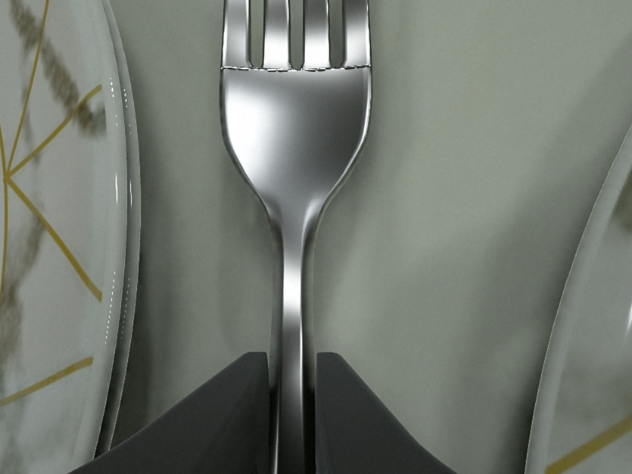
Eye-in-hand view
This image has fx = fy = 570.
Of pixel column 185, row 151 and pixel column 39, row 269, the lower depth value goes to pixel column 39, row 269.
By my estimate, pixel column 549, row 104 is 9.2 centimetres from the camera.
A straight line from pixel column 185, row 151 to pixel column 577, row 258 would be 8.7 centimetres long.
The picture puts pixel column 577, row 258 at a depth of 6.5 centimetres.
